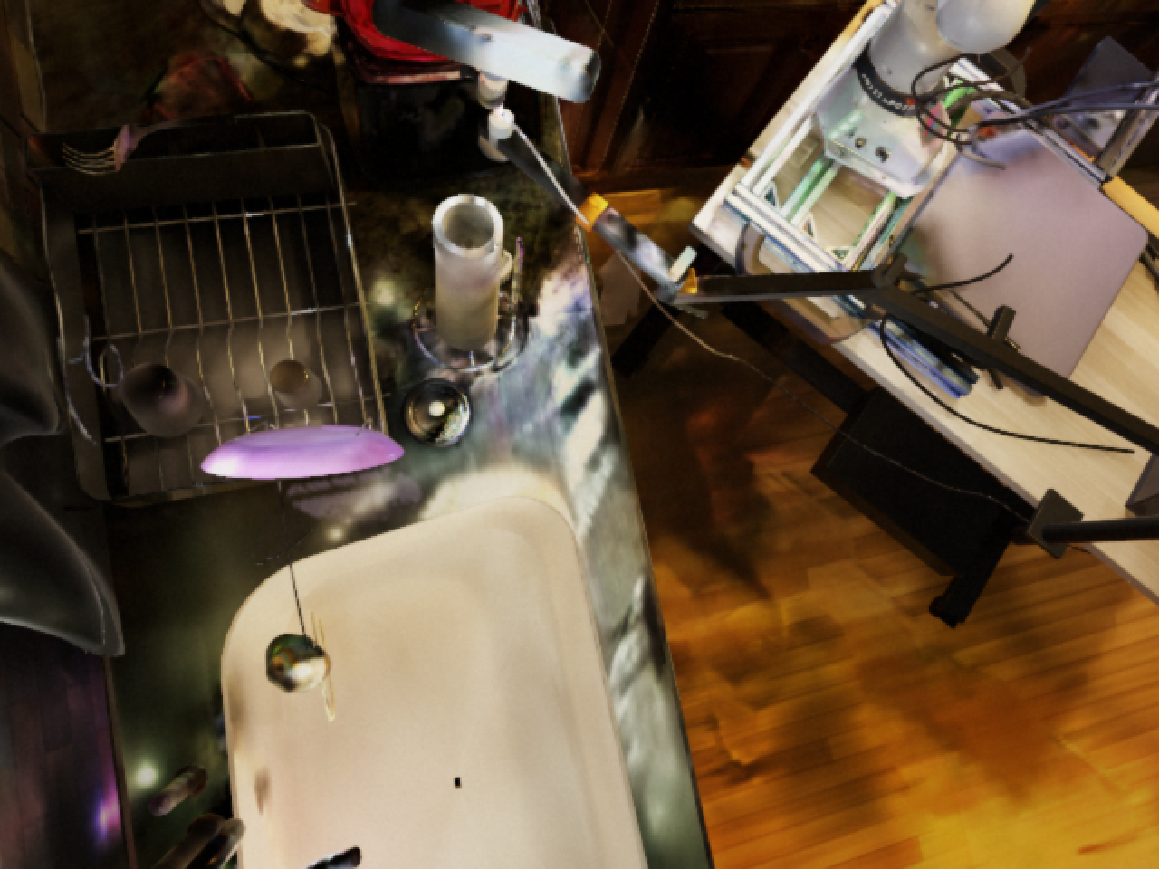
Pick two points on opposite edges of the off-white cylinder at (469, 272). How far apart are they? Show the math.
Physical span ≈ 6.1 cm
Edges: (436, 272), (499, 272)
Span in the image = 499 - 436 = 63 px
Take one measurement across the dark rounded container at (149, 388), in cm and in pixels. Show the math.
Physical span ≈ 6.4 cm
Edges: (137, 421), (184, 374)
Span in the image = √((184 - 137)² + (421 - 374)²) = 66 px
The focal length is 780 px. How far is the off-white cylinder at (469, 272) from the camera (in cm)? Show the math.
Depth = focal length · physical span / span in the image = 780 · 6.1 / 63 = 75.5 cm
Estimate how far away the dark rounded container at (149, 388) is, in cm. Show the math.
Depth = focal length · physical span / span in the image = 780 · 6.4 / 66 = 75.6 cm
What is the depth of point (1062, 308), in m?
1.242
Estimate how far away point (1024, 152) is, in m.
1.281
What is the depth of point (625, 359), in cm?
187.4
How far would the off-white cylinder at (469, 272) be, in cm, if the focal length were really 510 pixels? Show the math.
Depth = focal length · physical span / span in the image = 510 · 6.1 / 63 = 49.4 cm
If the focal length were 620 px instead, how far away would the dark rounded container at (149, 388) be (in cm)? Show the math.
Depth = focal length · physical span / span in the image = 620 · 6.4 / 66 = 60.1 cm
